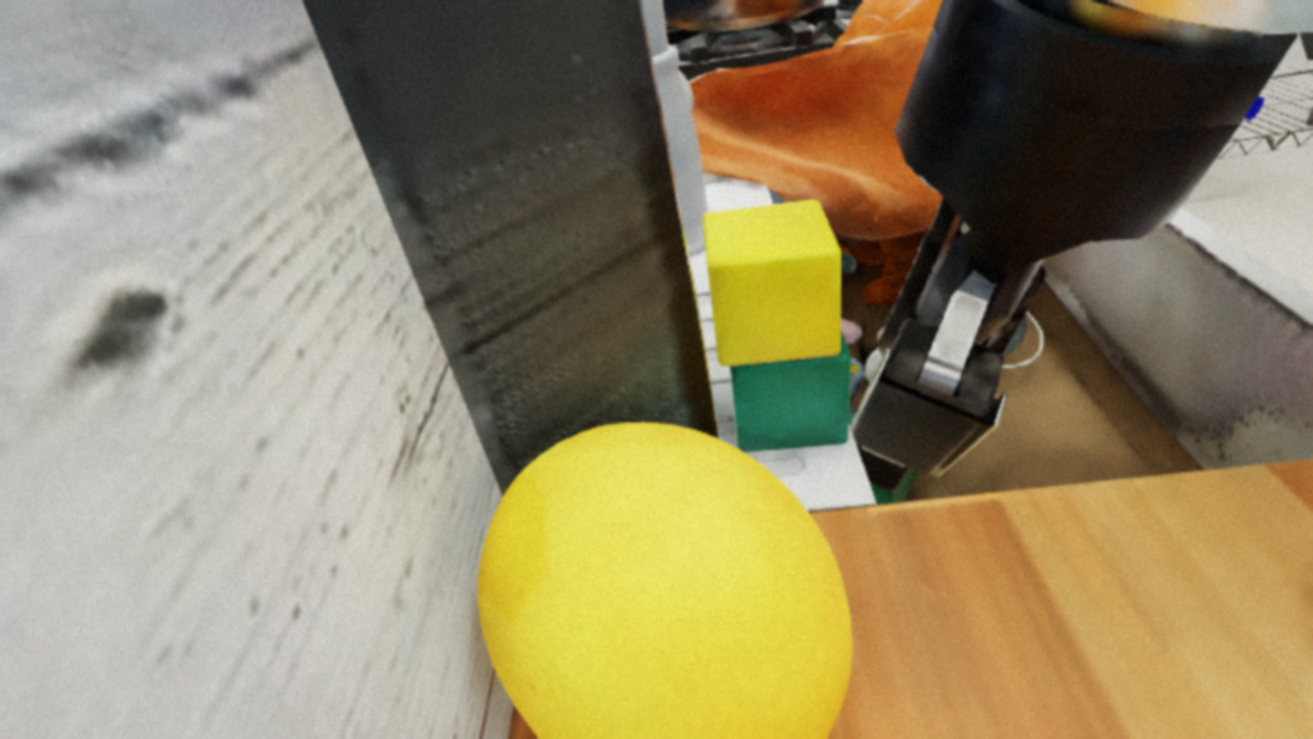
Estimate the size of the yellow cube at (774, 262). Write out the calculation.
True size ≈ 3.9 cm
Edge pixels: (768, 205), (785, 360)
Size in pixels = √((785 - 768)² + (360 - 205)²) = 156 px
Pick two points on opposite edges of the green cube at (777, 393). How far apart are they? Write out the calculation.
True size ≈ 2.9 cm
Edge pixels: (731, 397), (849, 387)
Size in pixels = √((849 - 731)² + (397 - 387)²) = 118 px
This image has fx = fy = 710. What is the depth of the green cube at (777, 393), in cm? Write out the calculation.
Depth = focal length × true size / size in pixels = 710 × 2.9 / 118 = 17.4 cm
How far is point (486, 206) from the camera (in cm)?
11.6
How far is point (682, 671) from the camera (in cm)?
9.0
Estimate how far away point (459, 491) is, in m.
0.131
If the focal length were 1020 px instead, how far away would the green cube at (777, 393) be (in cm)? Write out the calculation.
Depth = focal length × true size / size in pixels = 1020 × 2.9 / 118 = 25.1 cm
